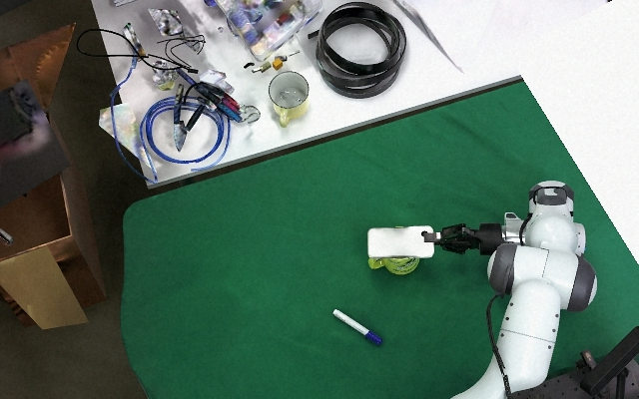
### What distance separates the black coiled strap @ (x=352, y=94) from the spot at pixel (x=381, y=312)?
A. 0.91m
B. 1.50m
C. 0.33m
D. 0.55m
D

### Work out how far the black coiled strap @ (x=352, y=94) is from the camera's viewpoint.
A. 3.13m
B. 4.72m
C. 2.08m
B

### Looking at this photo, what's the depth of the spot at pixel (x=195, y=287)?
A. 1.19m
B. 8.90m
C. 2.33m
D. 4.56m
D

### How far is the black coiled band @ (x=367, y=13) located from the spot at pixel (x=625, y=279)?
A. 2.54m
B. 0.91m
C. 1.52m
B

